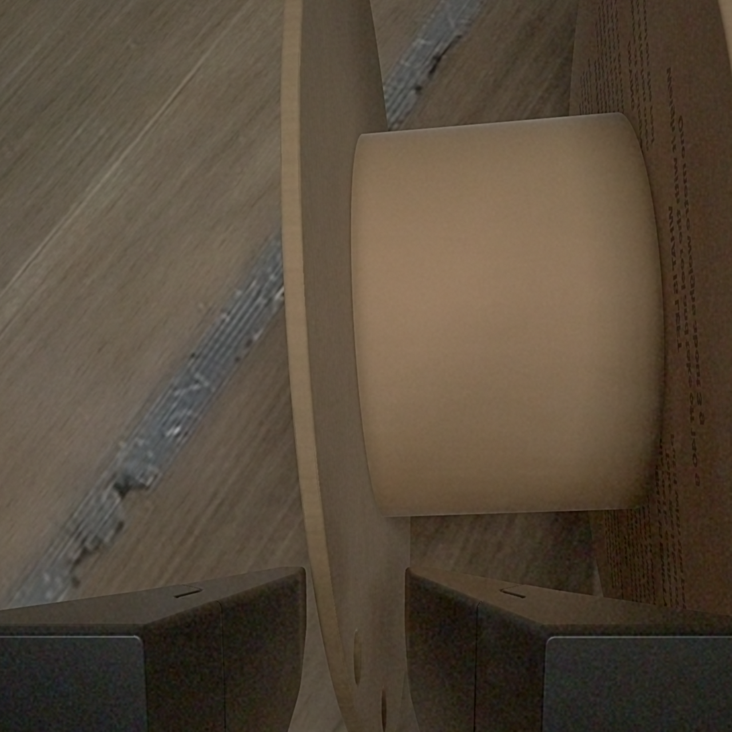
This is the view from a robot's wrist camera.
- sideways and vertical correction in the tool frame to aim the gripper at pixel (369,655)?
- To line the gripper up with pixel (369,655) in its own frame, it should move 0.2 cm to the right and 2.5 cm down.
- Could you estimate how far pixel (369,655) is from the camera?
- Pixel (369,655) sits 16.7 cm from the camera.
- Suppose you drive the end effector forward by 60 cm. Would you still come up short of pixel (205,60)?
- No
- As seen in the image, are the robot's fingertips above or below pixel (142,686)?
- In the image, the robot's fingertips are above pixel (142,686).
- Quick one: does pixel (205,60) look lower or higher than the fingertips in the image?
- Pixel (205,60) is higher in the image.
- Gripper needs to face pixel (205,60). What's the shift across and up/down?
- Centering the claw on pixel (205,60) means moving it 7.2 cm to the left and 12.8 cm up.
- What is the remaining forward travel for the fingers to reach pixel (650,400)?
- The axial distance from the jaws to pixel (650,400) is 3.4 cm.
